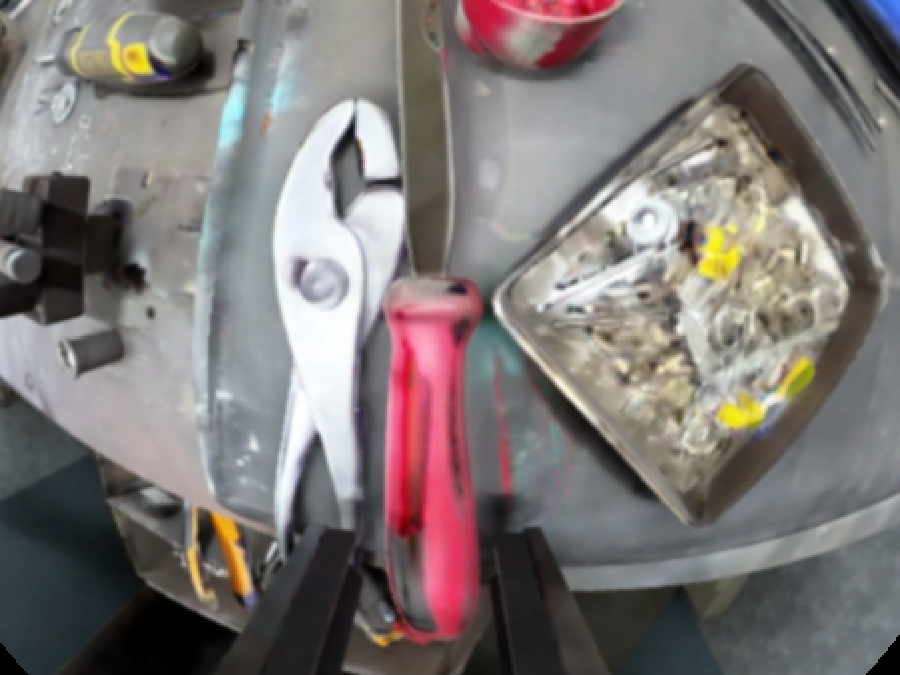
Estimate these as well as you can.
Question: which one closer to gripper, point [632, 347] or point [546, 109]?
Answer: point [632, 347]

Question: How far forward must the end effector still travel before its fingertips draw level with the slip joint pliers at [327, 335], in mm? Number only.
Answer: 21

Question: what in-plane offset gets the end effector aligned with the slip joint pliers at [327, 335] in the wrist cam view
Give it in mm. Number only. Count right and down as positive.
Answer: -26, -56

